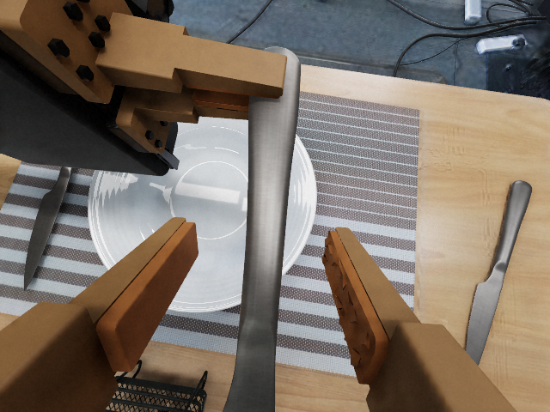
Operator: Across and up/down, how far is the black wire cutlery basket at (x=142, y=404) from where the TCP is pointing in inches? Answer in JSON. Count right and up as positive.
Robot: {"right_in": -3.6, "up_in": -6.1}
Operator: After a 0.5 inches push forward along its pointing axis, is the end effector still shy of the black wire cutlery basket at (x=142, y=404)? Answer in JSON.
Robot: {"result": true}
Operator: In the wrist cam, what up/down offset separates the end effector's pointing axis from the silver knife at (x=267, y=155) in inches? Answer in JSON. Positive means up.
Robot: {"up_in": 0.9}
Operator: Do the fingers need to come up or go down in the wrist cam's view to aim at the surface at (x=534, y=391)? Answer in JSON.
Robot: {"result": "down"}
Operator: Is my end effector aligned on the surface at (x=249, y=80) inside 0.98 inches? Answer in JSON.
Robot: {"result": false}
Operator: In this wrist-cam shot, is the surface at (x=534, y=391) on the left or the right side of the fingers? Answer in JSON.
Robot: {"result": "right"}
